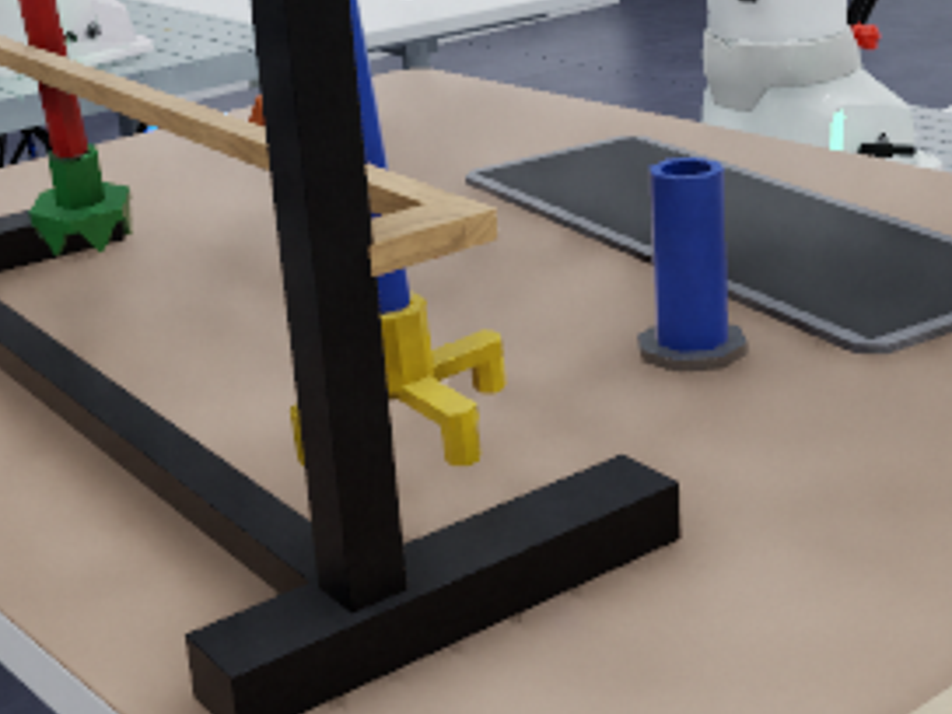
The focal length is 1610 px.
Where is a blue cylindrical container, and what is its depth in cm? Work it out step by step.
Location: (694, 295)
Endpoints: (693, 157), (693, 371)
Span in pixels = 371 - 157 = 214 px
Physical span ~ 9.2 cm
Distance from the camera = focal length * physical span / span in pixels = 1610 * 9.2 / 214 = 69.2 cm
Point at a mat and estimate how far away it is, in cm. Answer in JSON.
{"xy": [806, 236], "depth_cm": 83.0}
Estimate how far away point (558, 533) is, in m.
0.519
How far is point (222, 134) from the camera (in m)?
0.594
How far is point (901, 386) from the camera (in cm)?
66.3
